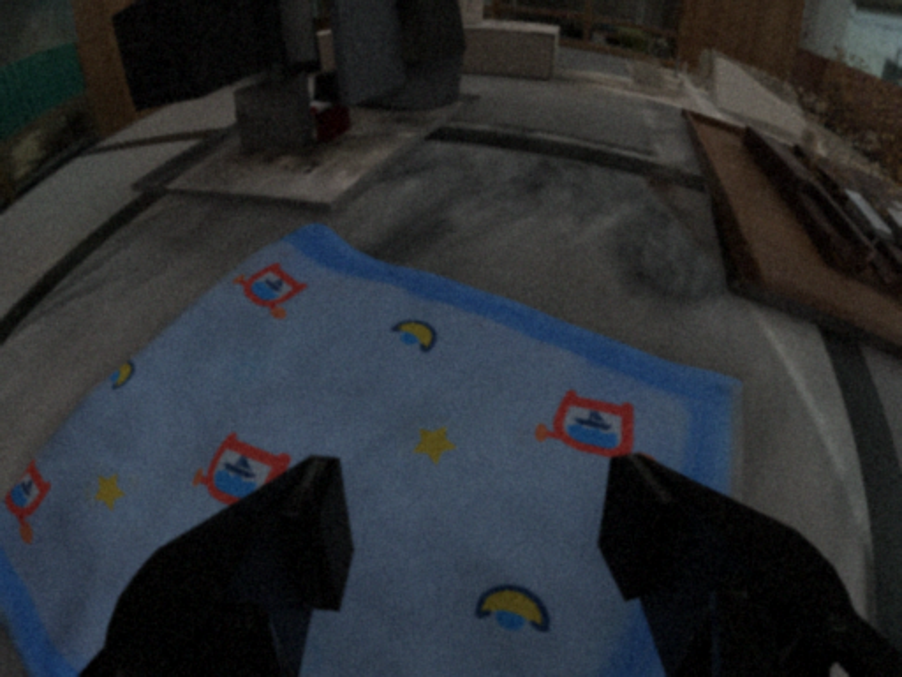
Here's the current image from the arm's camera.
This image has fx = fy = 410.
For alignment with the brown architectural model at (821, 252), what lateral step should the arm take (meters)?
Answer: Right: 0.293 m.
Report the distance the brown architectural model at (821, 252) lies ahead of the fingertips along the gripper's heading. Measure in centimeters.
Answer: 16.0 cm.
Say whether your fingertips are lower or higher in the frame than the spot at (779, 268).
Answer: Lower.
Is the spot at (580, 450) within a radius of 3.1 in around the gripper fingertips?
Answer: Yep.
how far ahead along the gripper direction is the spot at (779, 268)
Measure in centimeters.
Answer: 13.5 cm.
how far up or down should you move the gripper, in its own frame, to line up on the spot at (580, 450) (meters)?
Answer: Down: 0.013 m.
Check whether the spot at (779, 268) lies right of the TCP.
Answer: Yep.
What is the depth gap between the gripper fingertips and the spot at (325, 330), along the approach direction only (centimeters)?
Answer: 10.0 cm.
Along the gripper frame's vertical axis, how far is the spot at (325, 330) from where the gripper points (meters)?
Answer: Up: 0.019 m.
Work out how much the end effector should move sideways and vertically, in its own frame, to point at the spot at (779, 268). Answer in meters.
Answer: Right: 0.212 m, up: 0.055 m.
